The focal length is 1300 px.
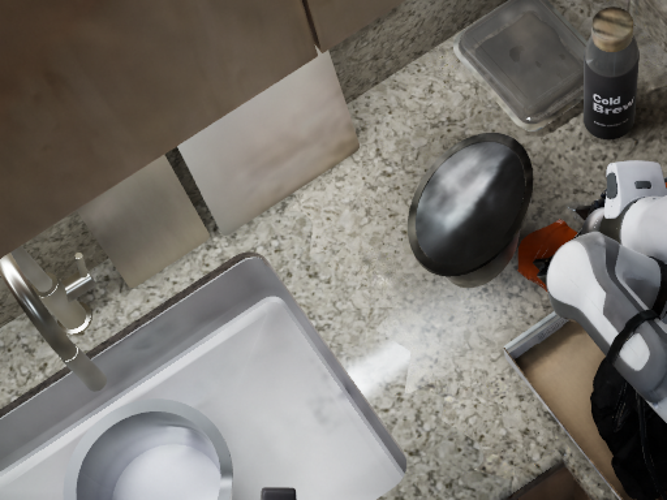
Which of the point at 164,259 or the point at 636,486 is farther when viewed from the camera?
the point at 164,259

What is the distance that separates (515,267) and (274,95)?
0.397 meters

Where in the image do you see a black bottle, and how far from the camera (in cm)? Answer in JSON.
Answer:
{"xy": [609, 107], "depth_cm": 173.5}

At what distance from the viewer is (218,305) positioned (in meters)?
1.902

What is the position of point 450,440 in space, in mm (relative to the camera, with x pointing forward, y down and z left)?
(1665, 245, -149)

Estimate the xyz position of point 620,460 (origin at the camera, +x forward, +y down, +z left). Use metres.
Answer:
(1.574, 0.255, -0.348)

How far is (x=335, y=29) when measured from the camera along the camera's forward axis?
122.8 cm

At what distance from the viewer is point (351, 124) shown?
1.826m

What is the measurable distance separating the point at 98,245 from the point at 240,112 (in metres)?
0.300

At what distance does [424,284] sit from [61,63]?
81.4 cm

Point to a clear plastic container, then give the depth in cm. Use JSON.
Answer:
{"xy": [521, 37], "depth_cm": 184.7}

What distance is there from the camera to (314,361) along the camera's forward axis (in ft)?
6.221

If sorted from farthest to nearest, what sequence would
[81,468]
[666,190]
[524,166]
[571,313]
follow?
[81,468]
[524,166]
[666,190]
[571,313]

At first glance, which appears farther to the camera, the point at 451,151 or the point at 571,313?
the point at 451,151

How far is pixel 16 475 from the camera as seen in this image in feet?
6.226

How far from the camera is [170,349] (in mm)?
1919

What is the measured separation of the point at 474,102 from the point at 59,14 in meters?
0.960

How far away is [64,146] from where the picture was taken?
1137mm

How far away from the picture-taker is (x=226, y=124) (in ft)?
5.579
